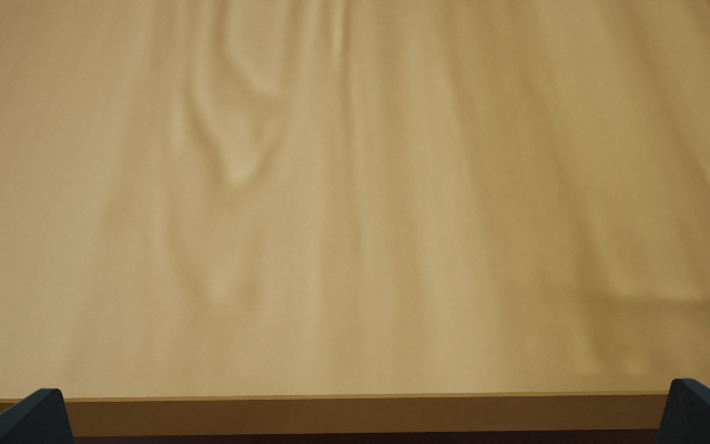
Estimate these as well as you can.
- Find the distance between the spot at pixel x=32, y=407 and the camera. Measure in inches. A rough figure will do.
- 4in.
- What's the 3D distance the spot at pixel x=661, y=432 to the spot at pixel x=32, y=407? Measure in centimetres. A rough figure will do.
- 9cm.
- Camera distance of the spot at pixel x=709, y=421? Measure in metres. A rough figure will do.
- 0.10m.
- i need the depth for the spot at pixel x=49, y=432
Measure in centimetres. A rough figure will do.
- 11cm.
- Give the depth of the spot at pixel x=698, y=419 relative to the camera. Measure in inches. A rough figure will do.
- 4in.
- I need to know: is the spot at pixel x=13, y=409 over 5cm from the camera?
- Yep.
